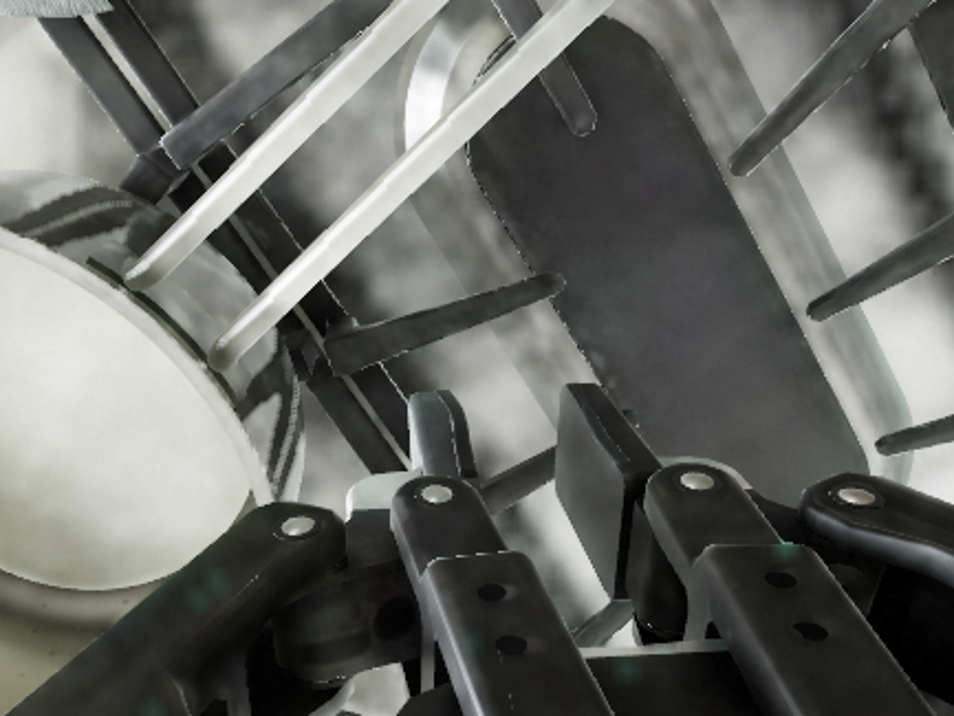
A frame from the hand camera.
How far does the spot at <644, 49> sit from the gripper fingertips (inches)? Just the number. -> 8.1
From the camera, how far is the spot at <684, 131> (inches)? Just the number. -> 12.8
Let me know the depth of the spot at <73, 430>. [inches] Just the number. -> 12.6
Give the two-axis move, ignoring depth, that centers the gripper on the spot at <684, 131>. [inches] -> 3.7 right / 1.2 up
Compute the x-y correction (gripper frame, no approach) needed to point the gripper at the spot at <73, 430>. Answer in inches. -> 4.4 left / 2.2 down
